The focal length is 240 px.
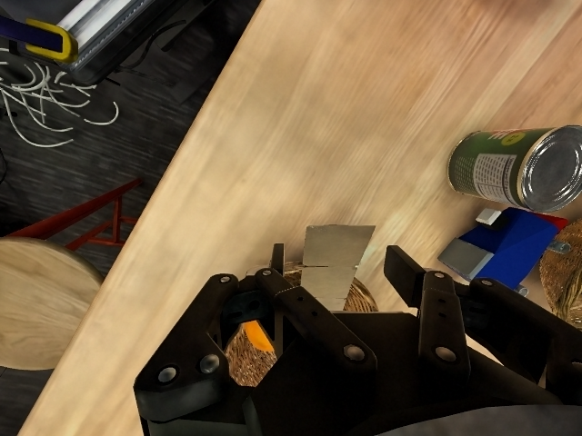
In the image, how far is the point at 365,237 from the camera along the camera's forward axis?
0.530 ft

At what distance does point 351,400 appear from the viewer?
0.197 ft

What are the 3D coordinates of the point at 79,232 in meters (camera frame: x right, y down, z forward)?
(-1.010, 0.067, 1.161)

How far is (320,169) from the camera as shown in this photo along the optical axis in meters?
0.233

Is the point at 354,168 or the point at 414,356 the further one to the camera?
the point at 354,168

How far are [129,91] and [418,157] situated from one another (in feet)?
4.007

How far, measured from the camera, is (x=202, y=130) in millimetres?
207

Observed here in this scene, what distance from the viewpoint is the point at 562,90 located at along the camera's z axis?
25.1cm

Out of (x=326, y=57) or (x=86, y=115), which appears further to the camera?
(x=86, y=115)

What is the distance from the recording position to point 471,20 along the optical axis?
217 mm

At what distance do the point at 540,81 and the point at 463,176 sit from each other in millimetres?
129

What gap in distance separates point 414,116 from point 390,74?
4.5 cm

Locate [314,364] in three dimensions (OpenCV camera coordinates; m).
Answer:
(0.007, 0.042, 0.070)

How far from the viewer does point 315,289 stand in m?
0.214

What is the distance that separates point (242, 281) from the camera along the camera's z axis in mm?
117

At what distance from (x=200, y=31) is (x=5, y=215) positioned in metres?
1.190

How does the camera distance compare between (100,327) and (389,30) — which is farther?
(100,327)
